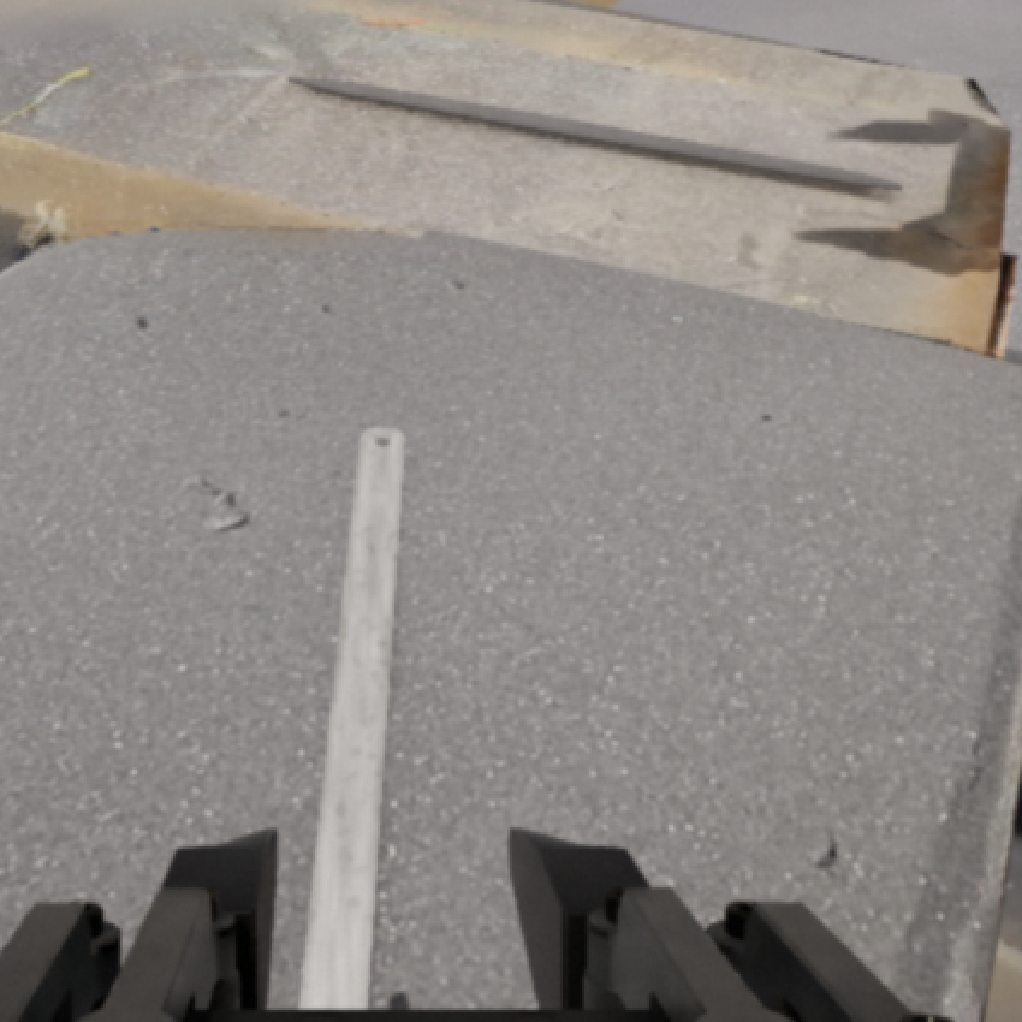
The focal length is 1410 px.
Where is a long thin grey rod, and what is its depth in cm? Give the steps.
Location: (674, 145)
Edges: (288, 79), (901, 187)
Apparent span = √((901 − 288)² + (187 − 79)²) = 622 px
Real span ≈ 24.8 cm
Distance = focal length × real span ÷ apparent span = 1410 × 24.8 ÷ 622 = 56.2 cm
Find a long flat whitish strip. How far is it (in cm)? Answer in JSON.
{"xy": [345, 890], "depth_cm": 29.6}
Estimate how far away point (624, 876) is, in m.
0.180
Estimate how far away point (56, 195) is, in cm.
53.3
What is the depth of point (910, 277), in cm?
48.1
